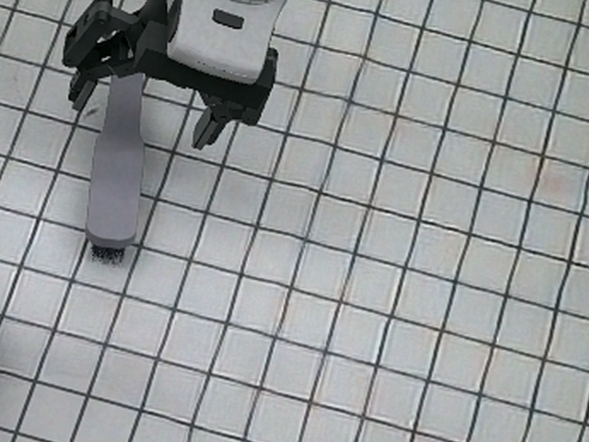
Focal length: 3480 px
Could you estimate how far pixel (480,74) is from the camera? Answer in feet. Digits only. 9
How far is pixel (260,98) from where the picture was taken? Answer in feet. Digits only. 8
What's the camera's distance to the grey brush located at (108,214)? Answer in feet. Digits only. 8
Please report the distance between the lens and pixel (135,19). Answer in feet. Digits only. 8
